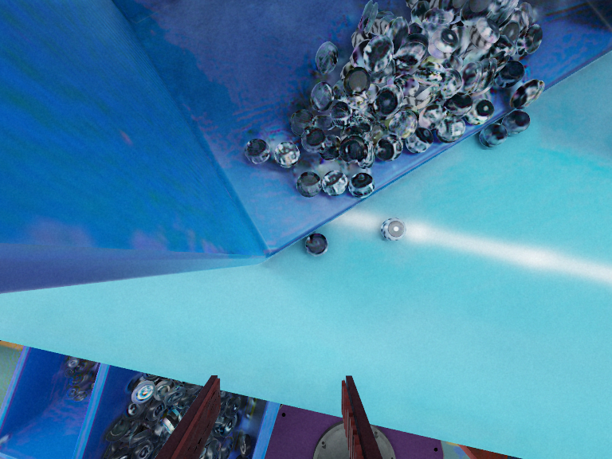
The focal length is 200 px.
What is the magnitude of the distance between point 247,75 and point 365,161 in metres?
0.151

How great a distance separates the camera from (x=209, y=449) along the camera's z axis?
0.381 metres

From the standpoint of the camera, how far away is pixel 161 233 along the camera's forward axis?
0.060m

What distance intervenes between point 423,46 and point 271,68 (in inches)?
5.33

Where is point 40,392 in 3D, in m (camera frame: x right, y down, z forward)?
(-0.938, 0.575, 0.689)

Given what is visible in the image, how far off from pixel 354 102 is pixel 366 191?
0.076m

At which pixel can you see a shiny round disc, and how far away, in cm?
[512, 126], 19.4 cm

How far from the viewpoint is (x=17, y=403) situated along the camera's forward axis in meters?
0.631

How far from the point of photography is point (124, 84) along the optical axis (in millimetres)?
100

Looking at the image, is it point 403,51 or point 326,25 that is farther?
point 326,25

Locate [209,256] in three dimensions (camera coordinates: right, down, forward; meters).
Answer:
(-0.041, 0.012, 0.082)

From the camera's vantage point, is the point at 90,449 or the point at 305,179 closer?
the point at 305,179

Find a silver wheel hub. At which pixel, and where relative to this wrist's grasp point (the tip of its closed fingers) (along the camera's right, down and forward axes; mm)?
(398, 230), offset (104, -100, 66)

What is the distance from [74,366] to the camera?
2.328 feet

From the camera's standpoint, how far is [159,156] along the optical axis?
0.294 feet

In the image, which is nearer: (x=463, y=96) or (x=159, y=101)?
(x=159, y=101)

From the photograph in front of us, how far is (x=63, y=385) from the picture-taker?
0.765m

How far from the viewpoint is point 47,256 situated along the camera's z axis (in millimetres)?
32

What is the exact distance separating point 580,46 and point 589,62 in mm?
18
